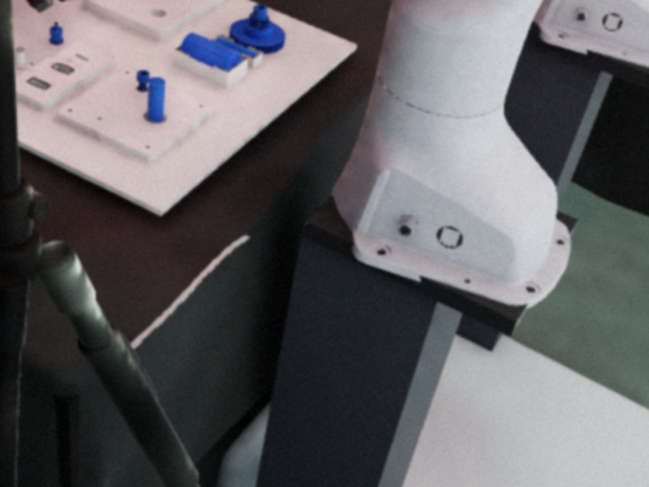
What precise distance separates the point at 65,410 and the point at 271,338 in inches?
14.72

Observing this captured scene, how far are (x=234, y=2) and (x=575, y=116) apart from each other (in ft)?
1.485

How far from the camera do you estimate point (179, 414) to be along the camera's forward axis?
3.155 ft

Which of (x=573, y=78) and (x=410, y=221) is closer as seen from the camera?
(x=410, y=221)

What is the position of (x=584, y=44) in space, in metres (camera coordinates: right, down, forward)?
(0.314, -0.240, 1.227)

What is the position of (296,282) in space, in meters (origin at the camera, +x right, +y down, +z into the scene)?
(-0.027, 0.037, 0.970)

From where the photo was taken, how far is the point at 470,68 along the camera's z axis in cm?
78.6

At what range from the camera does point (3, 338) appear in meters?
0.603

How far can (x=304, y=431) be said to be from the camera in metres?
1.086

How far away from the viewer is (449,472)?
1387mm

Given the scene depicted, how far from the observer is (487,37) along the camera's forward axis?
2.526ft

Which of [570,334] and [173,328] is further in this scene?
[570,334]

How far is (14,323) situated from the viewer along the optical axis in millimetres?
603

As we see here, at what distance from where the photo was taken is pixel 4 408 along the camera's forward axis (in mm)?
625

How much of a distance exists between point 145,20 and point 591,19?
0.530m

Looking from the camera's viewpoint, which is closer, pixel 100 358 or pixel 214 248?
pixel 100 358

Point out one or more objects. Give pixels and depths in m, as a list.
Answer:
- blue peg (159, 100): 0.966 m
- large blue cylinder (216, 54): 1.051 m
- light stand (2, 235): 0.596 m

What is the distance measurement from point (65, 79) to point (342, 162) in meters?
0.321
